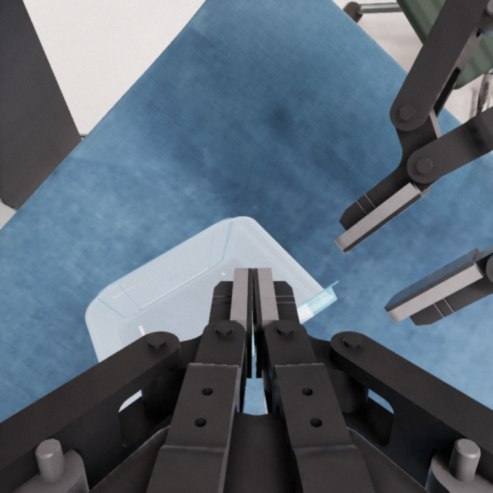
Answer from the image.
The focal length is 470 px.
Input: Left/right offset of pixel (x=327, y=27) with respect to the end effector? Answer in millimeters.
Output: 59 millimetres right
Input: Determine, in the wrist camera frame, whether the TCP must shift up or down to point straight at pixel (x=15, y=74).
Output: Up
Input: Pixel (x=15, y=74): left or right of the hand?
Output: Left
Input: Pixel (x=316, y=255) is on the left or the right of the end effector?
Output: Right
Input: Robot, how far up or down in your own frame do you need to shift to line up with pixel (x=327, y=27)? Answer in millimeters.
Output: 91 millimetres up
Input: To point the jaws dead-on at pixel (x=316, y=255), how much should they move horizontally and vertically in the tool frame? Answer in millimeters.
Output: 49 millimetres right, 60 millimetres down
